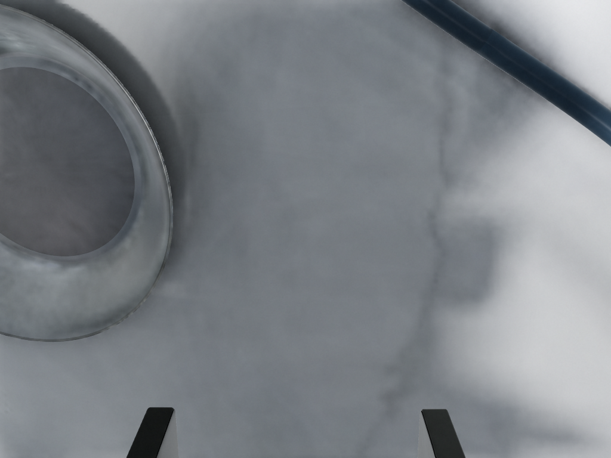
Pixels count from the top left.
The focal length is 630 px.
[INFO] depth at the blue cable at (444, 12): 18 cm
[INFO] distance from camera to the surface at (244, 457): 30 cm
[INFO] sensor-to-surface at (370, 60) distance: 21 cm
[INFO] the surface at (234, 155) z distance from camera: 24 cm
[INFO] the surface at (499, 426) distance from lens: 27 cm
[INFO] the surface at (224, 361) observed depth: 28 cm
